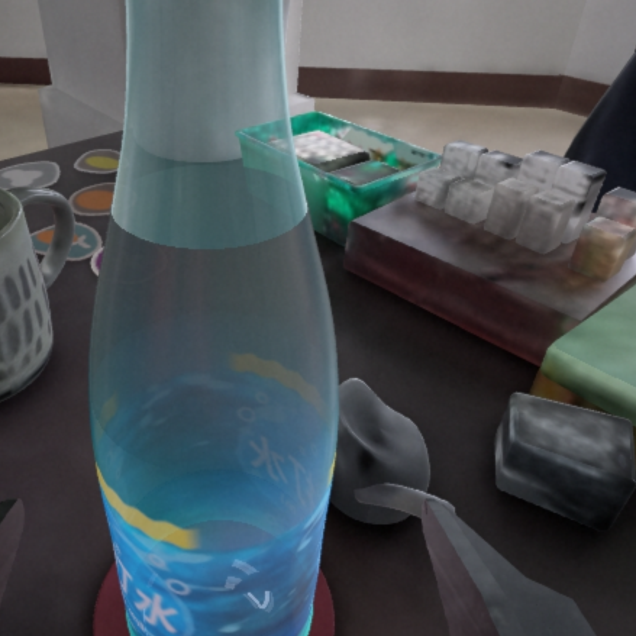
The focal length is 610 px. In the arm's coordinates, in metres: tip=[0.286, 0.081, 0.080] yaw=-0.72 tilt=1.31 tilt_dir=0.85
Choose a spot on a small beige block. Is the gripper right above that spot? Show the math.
Small beige block: at (613, 238)
Going straight down, the gripper lands at: (224, 630)
Error right in the image ~ 0.211 m
Error up in the image ~ 0.208 m
Image right, in the arm's axes = (cos(yaw), sin(yaw)) = (cos(-0.72), sin(-0.72)) = (0.752, -0.659)
Image up, in the arm's axes = (-sin(yaw), cos(yaw)) = (0.659, 0.752)
Move = error right * image right + error up * image up = 0.211 * (0.752, -0.659) + 0.208 * (0.659, 0.752) = (0.296, 0.017) m
Goal = tip + move = (0.286, 0.081) + (0.296, 0.017) = (0.582, 0.098) m
Distance to move = sqrt(0.296**2 + 0.017**2) = 0.296 m
Lined up (within 0.02 m)? 0.296 >= 0.02, so no
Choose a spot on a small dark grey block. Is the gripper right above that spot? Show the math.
Small dark grey block: at (552, 461)
Going straight down, the gripper lands at: (224, 630)
Error right in the image ~ 0.137 m
Error up in the image ~ 0.082 m
Image right, in the arm's axes = (cos(yaw), sin(yaw)) = (cos(-0.72), sin(-0.72)) = (0.752, -0.659)
Image up, in the arm's axes = (-sin(yaw), cos(yaw)) = (0.659, 0.752)
Move = error right * image right + error up * image up = 0.137 * (0.752, -0.659) + 0.082 * (0.659, 0.752) = (0.157, -0.029) m
Goal = tip + move = (0.286, 0.081) + (0.157, -0.029) = (0.443, 0.052) m
Distance to move = sqrt(0.157**2 + (-0.029)**2) = 0.160 m
Lined up (within 0.02 m)? 0.160 >= 0.02, so no
